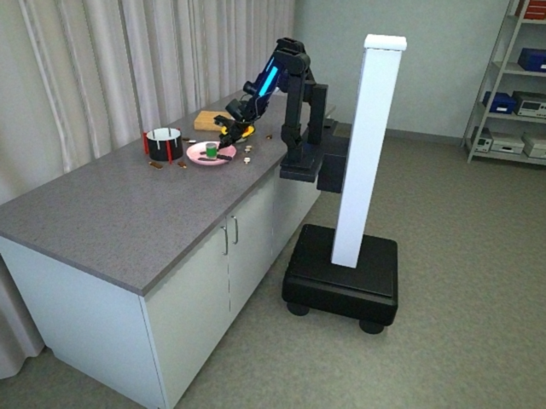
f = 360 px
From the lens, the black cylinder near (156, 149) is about 1.59 m away.
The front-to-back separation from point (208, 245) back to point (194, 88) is 0.88 m.
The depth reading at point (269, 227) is 1.90 m.
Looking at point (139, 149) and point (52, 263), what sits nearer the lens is point (52, 263).
